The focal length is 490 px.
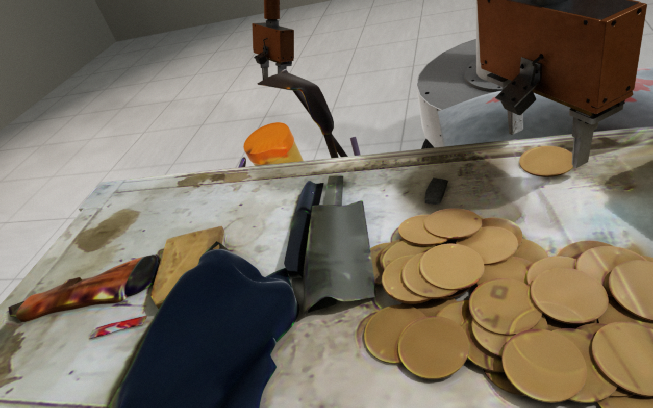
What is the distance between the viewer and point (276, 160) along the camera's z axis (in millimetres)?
1100

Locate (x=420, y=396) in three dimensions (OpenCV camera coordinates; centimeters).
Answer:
(7.1, 14.7, 37.2)

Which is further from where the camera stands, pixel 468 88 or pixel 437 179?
pixel 468 88

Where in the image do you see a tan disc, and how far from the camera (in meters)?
[559, 164], 0.535 meters

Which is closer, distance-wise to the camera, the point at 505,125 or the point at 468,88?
the point at 505,125

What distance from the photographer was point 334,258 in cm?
48.4

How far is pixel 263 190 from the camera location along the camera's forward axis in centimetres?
64.2

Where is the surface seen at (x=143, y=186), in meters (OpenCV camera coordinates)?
(-0.274, -0.026, 0.729)

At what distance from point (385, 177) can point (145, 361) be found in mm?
335

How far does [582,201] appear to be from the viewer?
489 millimetres

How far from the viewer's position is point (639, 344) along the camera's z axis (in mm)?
353

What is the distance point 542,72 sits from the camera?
0.47 m

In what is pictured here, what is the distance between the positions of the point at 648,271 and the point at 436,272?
0.549ft

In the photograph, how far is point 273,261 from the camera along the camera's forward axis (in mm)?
531

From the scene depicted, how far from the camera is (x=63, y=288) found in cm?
54.6

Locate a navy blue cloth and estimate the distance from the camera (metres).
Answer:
(244, 308), 0.450 metres

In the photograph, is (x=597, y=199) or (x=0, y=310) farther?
(x=0, y=310)

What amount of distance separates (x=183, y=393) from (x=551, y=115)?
0.71 metres

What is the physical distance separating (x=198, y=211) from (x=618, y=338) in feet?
1.59
